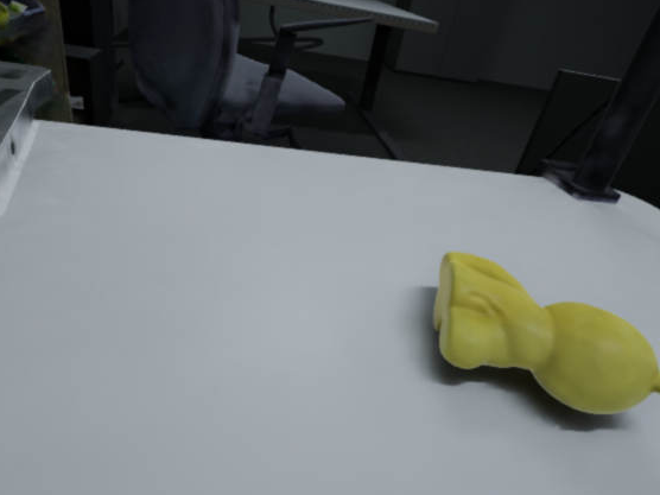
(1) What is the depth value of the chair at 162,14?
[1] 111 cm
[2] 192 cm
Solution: 1
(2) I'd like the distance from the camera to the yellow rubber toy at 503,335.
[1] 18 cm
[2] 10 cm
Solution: 1
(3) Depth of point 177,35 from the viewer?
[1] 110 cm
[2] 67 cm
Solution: 1
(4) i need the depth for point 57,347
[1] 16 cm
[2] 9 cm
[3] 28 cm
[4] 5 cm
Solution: 1
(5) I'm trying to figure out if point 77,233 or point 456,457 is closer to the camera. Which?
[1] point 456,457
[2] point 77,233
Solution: 1
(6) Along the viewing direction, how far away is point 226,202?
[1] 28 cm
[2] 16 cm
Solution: 1
